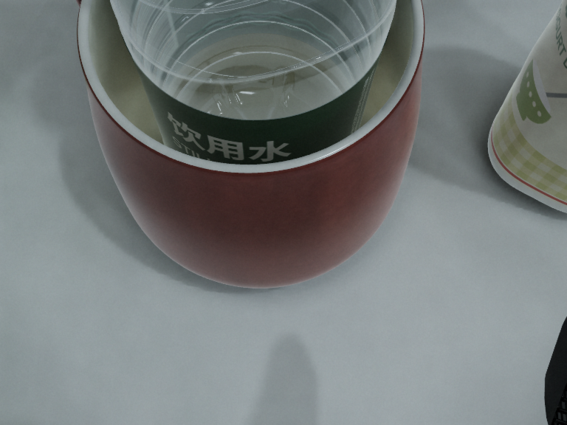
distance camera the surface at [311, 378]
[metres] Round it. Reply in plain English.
0.20m, roughly.
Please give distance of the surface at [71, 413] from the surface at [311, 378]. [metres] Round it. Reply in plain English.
Close to 0.08m.
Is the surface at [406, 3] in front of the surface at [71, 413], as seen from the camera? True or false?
true
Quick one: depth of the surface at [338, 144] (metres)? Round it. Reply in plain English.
About 0.13m.
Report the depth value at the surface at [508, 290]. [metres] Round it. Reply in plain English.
Estimated at 0.21m.
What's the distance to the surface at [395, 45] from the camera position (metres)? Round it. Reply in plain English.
That's 0.18m.
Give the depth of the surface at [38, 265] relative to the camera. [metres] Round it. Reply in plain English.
0.21m.
